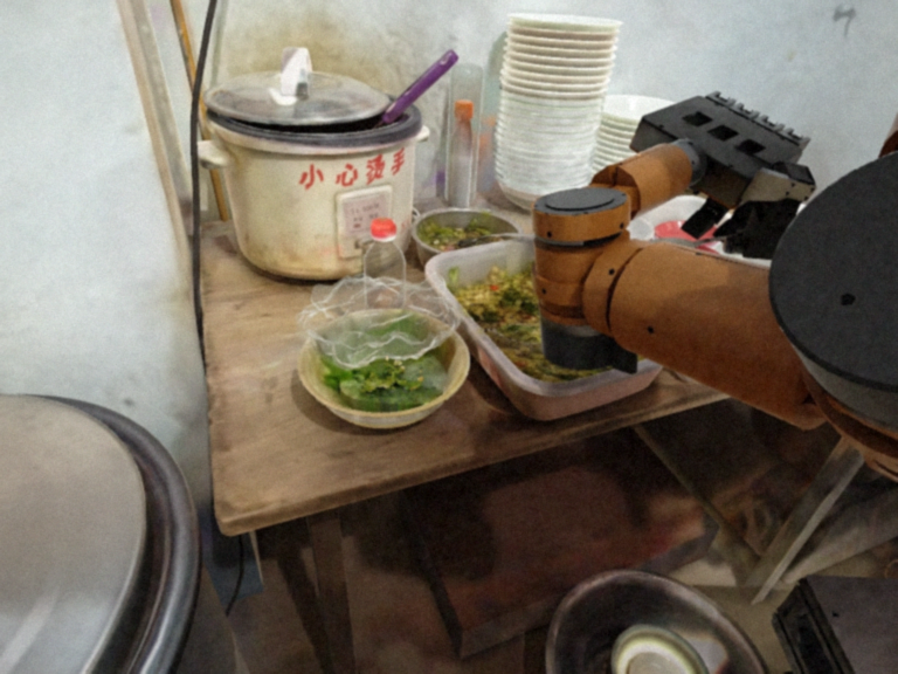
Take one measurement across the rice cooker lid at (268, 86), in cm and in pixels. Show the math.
Physical size ≈ 21.9 cm
Edges: (211, 86), (372, 86)
Size in pixels = 372 - 211 = 161 px
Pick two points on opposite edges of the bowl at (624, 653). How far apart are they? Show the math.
Physical size ≈ 14.8 cm
Edges: (612, 648), (694, 648)
Size in pixels = 694 - 612 = 82 px
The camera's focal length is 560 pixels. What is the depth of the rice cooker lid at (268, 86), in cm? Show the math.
Distance = focal length * physical size / size in pixels = 560 * 21.9 / 161 = 76.2 cm
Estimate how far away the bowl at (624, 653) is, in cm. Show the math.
Distance = focal length * physical size / size in pixels = 560 * 14.8 / 82 = 101.1 cm
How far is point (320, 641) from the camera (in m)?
1.109
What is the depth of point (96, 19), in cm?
54.8
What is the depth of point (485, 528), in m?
1.193
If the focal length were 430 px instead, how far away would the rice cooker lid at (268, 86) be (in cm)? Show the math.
Distance = focal length * physical size / size in pixels = 430 * 21.9 / 161 = 58.5 cm
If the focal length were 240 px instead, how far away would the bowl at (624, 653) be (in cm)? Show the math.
Distance = focal length * physical size / size in pixels = 240 * 14.8 / 82 = 43.3 cm
